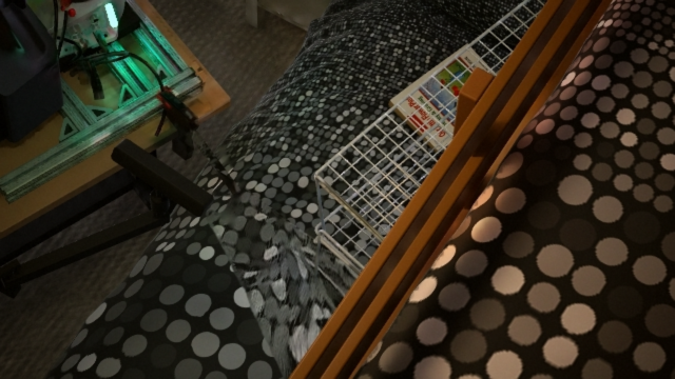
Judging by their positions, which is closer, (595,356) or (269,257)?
(595,356)

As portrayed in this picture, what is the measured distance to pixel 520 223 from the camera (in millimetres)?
3351

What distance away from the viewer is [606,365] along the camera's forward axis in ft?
10.627

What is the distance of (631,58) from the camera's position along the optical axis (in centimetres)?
348.7

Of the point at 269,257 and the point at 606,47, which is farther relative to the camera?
the point at 269,257

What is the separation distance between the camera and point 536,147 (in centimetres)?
342.5

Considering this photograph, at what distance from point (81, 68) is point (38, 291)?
2.500 feet

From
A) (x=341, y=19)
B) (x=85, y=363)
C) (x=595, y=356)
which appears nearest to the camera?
(x=595, y=356)

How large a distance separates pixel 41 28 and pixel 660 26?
130.2 cm

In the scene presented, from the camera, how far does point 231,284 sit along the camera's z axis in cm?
429.9

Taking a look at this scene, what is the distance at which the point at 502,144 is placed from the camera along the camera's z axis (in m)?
3.480

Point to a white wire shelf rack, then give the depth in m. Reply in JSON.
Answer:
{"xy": [366, 224], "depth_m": 3.962}

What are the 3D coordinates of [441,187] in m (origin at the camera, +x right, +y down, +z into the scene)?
(0.138, -0.002, 3.247)

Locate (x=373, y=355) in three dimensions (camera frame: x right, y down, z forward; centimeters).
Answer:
(4.9, 22.3, 328.3)

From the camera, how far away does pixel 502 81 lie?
3.302 meters

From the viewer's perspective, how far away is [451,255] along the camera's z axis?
10.987ft

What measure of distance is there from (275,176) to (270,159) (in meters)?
0.053

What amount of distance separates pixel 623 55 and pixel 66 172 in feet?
4.323
